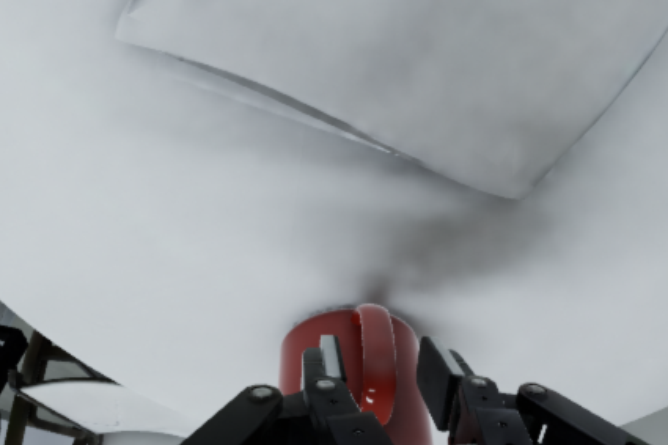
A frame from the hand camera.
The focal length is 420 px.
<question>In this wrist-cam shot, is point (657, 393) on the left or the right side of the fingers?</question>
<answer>Right.</answer>
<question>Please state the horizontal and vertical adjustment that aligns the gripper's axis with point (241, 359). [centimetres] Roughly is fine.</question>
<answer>7 centimetres left, 4 centimetres down.</answer>
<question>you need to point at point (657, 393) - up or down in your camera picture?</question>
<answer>Down.</answer>
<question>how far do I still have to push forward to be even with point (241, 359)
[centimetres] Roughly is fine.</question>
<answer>Approx. 9 centimetres.</answer>
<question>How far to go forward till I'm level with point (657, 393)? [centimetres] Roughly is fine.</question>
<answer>Approx. 14 centimetres.</answer>
